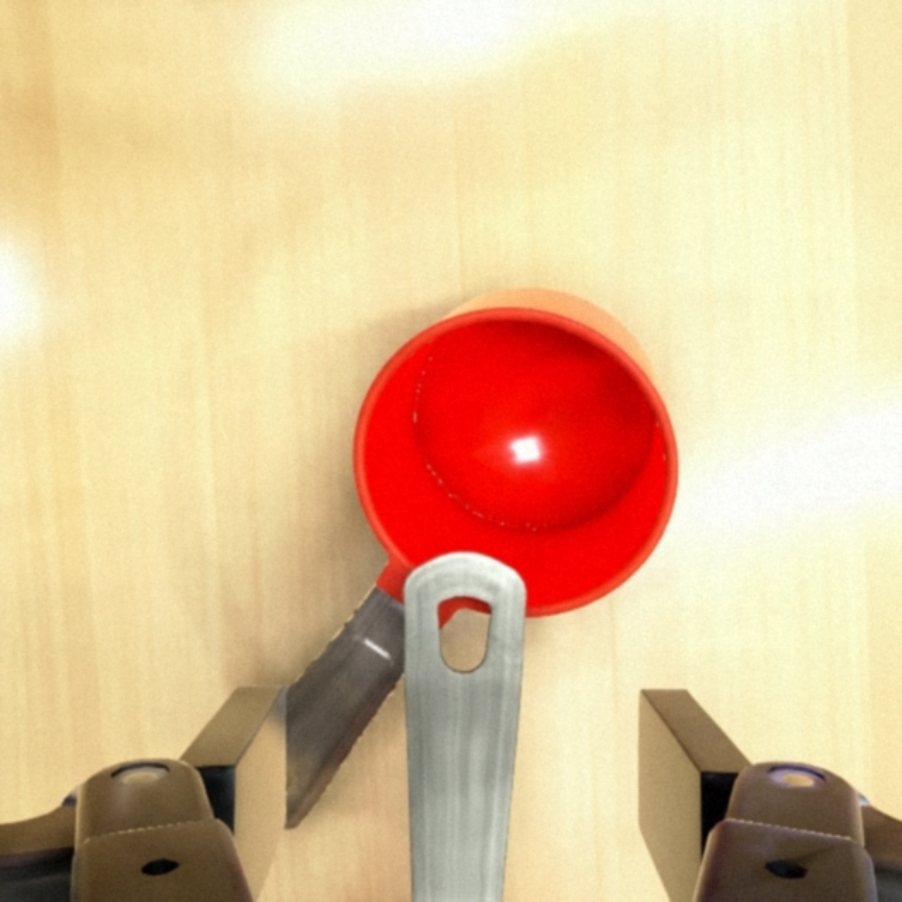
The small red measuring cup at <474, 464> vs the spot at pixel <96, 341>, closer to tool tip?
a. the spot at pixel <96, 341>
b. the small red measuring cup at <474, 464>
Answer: b. the small red measuring cup at <474, 464>
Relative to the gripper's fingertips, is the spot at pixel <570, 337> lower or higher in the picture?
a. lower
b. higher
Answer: b. higher
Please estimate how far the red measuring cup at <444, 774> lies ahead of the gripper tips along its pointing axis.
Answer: 0.007 metres
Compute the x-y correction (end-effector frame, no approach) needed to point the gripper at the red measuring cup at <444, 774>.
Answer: 0.003 metres left / 0.007 metres down
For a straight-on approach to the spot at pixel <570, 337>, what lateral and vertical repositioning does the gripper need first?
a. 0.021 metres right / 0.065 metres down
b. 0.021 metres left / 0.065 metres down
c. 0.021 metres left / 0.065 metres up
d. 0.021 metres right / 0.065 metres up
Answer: d. 0.021 metres right / 0.065 metres up
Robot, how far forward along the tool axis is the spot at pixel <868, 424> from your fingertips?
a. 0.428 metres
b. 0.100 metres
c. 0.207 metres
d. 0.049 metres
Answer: d. 0.049 metres
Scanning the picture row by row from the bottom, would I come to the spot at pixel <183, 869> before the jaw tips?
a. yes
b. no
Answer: a. yes
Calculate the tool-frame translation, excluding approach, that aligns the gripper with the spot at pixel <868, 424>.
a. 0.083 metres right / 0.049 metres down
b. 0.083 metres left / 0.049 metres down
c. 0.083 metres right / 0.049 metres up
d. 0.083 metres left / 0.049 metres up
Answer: c. 0.083 metres right / 0.049 metres up
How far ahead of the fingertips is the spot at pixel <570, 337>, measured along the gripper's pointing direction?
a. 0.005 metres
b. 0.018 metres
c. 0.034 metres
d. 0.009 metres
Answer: c. 0.034 metres
